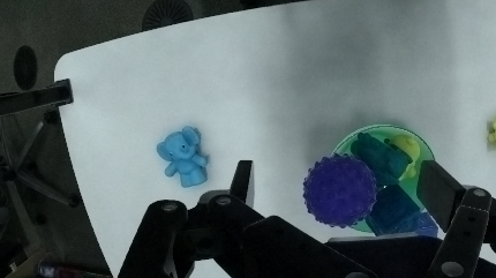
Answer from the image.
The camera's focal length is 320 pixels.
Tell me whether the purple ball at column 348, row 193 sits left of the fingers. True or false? False
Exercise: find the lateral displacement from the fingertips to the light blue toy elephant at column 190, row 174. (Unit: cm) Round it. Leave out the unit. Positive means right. -17
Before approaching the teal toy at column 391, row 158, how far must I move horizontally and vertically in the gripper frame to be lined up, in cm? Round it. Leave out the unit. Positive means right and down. [10, 7]
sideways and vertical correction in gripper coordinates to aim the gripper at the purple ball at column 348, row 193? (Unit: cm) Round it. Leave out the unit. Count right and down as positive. [4, 9]
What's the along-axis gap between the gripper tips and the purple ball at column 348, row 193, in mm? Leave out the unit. 124
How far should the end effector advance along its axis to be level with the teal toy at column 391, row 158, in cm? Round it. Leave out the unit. 17
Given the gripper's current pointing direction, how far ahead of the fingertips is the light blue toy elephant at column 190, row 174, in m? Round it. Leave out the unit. 0.28
